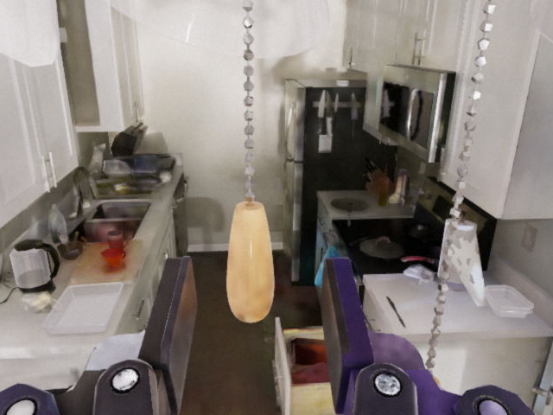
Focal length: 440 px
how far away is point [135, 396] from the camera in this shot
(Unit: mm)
84 millimeters
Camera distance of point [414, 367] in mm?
98 millimeters
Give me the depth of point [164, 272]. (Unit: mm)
119 millimeters
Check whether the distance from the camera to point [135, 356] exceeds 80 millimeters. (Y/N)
Y
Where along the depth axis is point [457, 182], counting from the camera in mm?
126 millimeters
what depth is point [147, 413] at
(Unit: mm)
81 millimeters
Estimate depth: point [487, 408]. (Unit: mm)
83 millimeters
